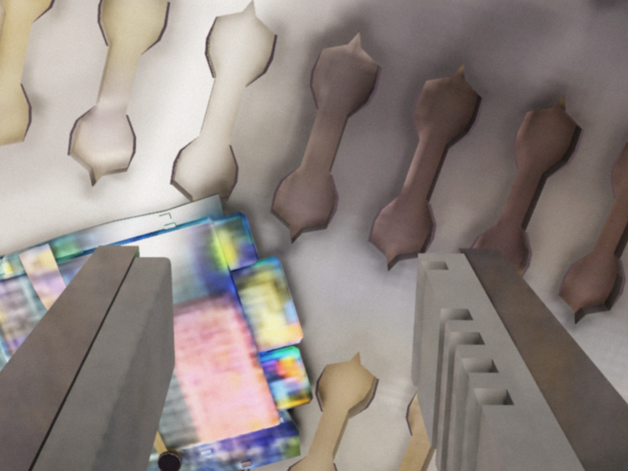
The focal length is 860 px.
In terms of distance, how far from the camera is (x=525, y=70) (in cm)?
12.0

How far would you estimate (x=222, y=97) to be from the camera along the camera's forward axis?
12.3cm

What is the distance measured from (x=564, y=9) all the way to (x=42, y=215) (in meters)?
0.079

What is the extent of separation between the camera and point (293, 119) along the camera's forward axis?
4.78 inches

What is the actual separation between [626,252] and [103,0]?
83mm

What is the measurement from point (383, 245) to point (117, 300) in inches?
2.75

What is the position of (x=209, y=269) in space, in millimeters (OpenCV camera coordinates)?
(-15, 5, 124)

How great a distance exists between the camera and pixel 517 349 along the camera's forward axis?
5.8 cm

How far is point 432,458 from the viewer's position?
140 mm

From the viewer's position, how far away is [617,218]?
130mm

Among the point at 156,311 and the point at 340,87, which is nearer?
the point at 156,311

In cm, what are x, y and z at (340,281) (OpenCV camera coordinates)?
(0.4, 0.7, 13.0)

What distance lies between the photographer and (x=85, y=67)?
11.8 centimetres

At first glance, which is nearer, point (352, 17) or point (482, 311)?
point (482, 311)

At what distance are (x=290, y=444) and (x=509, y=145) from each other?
0.187 ft

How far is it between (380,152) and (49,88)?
4.7 cm

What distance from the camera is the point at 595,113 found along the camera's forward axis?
122 mm

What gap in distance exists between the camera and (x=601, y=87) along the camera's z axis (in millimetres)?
121

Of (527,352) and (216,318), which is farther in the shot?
(216,318)

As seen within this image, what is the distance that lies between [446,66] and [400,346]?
0.043 m

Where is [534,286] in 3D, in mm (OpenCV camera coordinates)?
(33, 8, 130)
